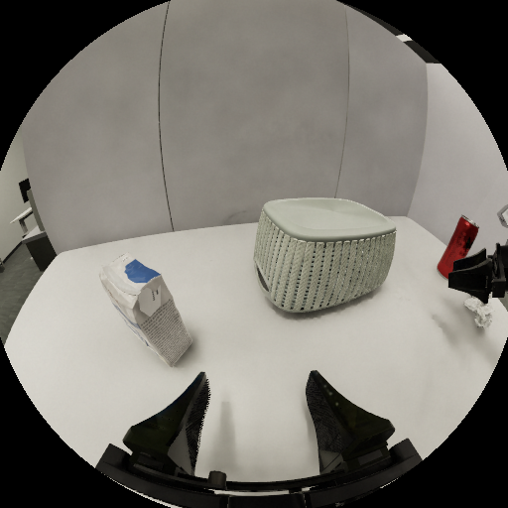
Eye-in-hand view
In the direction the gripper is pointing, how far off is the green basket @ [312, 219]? 111 mm
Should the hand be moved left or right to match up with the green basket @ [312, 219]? right
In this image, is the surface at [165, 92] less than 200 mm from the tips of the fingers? no
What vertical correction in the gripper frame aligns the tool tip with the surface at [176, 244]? up: 76 mm
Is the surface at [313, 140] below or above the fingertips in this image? above
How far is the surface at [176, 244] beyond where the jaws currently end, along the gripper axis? 255 mm
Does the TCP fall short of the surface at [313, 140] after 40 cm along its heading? no
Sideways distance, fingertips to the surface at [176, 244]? left: 161 mm
